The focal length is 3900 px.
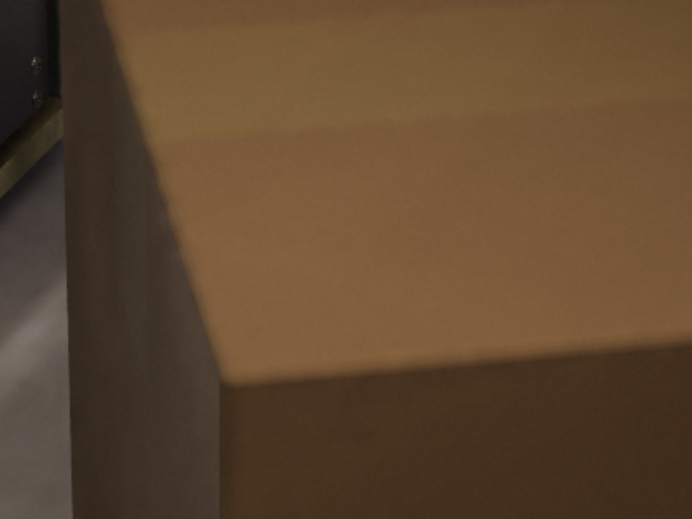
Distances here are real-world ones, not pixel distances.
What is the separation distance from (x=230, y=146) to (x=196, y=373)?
0.204 ft

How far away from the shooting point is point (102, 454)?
35.82 inches

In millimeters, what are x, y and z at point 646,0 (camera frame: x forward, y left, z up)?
(842, -65, 56)

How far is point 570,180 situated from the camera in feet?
2.534

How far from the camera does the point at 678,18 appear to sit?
0.835 meters

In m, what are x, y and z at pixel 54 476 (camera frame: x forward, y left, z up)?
(1.279, 0.096, -0.071)

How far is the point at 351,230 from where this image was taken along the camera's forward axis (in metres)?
0.754

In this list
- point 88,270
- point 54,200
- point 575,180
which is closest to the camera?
point 575,180

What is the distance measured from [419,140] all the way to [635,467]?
0.297 ft

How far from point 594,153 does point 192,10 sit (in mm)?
104

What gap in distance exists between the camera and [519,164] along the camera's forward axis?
30.62 inches

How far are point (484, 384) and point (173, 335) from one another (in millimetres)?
77

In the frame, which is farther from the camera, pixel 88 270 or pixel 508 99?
pixel 88 270

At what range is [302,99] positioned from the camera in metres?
0.801

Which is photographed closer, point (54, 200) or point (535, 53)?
point (535, 53)

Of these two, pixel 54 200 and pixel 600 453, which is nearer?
pixel 600 453

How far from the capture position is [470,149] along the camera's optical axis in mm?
783

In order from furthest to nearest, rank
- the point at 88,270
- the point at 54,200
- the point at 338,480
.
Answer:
the point at 54,200, the point at 88,270, the point at 338,480

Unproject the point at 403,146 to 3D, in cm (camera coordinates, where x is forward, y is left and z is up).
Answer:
(78.3, -1.2, 2.3)

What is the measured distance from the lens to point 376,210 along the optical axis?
0.761 m

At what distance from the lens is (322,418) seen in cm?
71.5

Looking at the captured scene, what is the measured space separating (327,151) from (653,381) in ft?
0.307
